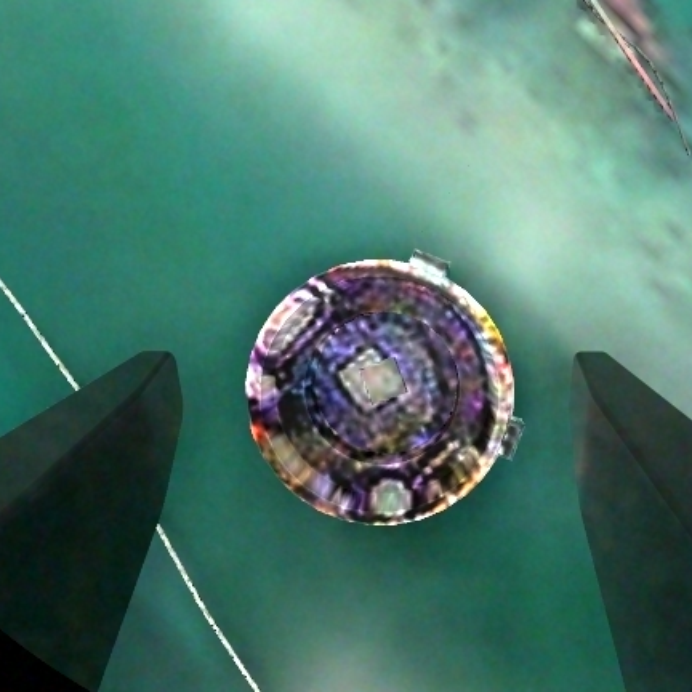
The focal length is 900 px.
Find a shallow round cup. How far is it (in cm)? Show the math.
Pixel: (367, 478)
Endpoints: (269, 466), (490, 318)
Apparent size = √((490 − 269)² + (466 − 318)²) = 266 px
Real size ≈ 3.8 cm
Depth = focal length × real size / apparent size = 900 × 3.8 / 266 = 12.9 cm
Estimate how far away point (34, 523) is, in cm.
8.6
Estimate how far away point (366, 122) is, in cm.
13.5
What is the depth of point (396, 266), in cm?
12.6
